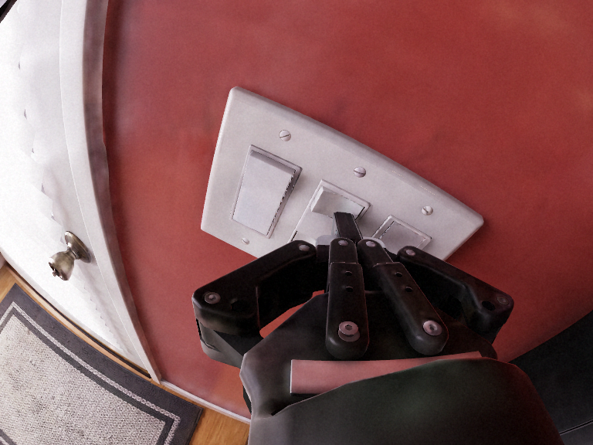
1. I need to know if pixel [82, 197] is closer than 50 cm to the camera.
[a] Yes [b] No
a
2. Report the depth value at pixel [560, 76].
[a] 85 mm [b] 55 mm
a
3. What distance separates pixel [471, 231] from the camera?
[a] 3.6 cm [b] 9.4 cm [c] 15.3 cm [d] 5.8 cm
c
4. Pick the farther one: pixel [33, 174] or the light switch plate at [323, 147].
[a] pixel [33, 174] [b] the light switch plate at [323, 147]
a
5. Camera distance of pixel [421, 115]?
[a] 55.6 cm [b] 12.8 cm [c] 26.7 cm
b
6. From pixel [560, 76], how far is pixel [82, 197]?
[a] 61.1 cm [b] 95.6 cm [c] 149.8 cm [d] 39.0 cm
d
